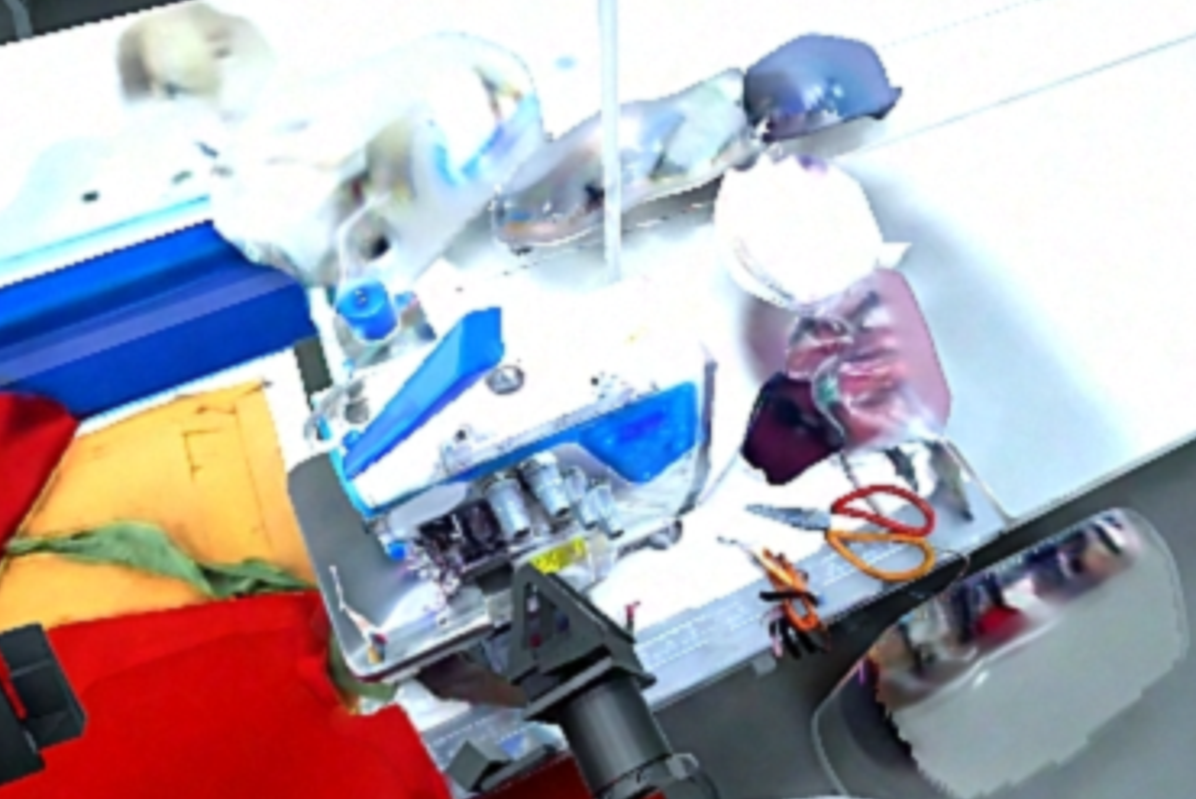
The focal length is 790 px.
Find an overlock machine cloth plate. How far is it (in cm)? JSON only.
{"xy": [395, 593], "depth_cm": 64.9}
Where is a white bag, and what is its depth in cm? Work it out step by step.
Location: (793, 234)
Edges: (737, 165), (845, 287)
Apparent span = √((845 − 737)² + (287 − 165)²) = 163 px
Actual span ≈ 16.8 cm
Depth = focal length × actual span ÷ apparent span = 790 × 16.8 ÷ 163 = 81.4 cm
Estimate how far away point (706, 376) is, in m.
0.61
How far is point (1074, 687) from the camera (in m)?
1.03
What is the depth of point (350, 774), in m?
0.65
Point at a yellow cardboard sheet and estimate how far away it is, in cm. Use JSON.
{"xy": [224, 483], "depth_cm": 80.0}
